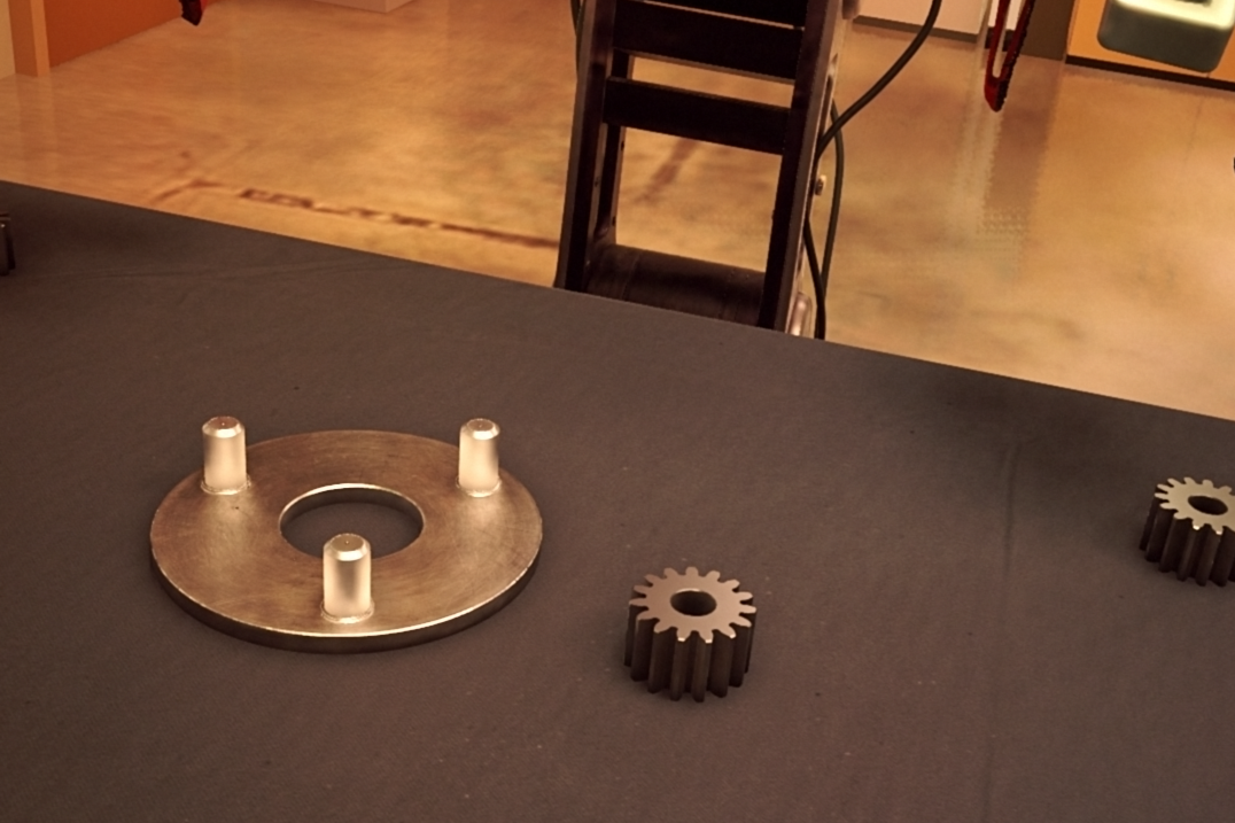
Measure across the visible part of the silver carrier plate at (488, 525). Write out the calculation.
True span: about 13.6 cm
Opposite edges: (150, 534), (541, 537)
Span in the image = sqrt((541 - 150)^2 + (537 - 534)^2) = 391 px
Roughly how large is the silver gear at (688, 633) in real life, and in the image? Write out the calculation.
True span: about 4.4 cm
Opposite edges: (680, 699), (697, 574)
Span in the image = sqrt((697 - 680)^2 + (699 - 574)^2) = 126 px
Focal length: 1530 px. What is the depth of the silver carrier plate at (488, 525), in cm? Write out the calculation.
Distance = focal length * true span / span in the image = 1530 * 13.6 / 391 = 53.2 cm
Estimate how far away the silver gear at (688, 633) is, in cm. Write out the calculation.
Distance = focal length * true span / span in the image = 1530 * 4.4 / 126 = 53.4 cm
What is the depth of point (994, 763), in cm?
49.0
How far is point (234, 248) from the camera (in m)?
0.78
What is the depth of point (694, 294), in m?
1.09
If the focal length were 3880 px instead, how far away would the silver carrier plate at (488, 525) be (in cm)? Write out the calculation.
Distance = focal length * true span / span in the image = 3880 * 13.6 / 391 = 135.0 cm
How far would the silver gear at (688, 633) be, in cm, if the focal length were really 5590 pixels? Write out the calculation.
Distance = focal length * true span / span in the image = 5590 * 4.4 / 126 = 195.2 cm
